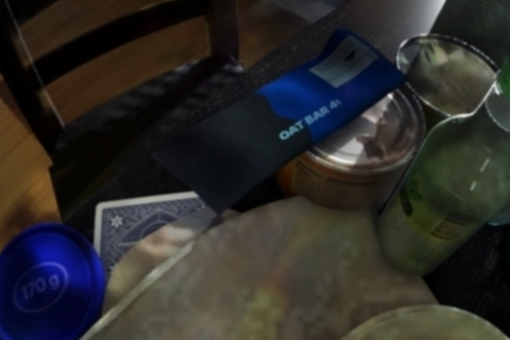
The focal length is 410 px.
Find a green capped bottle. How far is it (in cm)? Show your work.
Position in the image: (447, 205)
Edges: (420, 147), (498, 210)
Size in pixels = √((498 - 420)² + (210 - 147)²) = 100 px
Physical size ≈ 4.4 cm
Depth = focal length × physical size / size in pixels = 410 × 4.4 / 100 = 18.0 cm
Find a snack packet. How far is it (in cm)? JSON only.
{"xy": [275, 133], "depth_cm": 19.7}
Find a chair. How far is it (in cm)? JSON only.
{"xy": [127, 129], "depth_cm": 61.3}
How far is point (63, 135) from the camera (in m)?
0.592
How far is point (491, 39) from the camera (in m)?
0.280
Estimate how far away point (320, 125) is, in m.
0.204
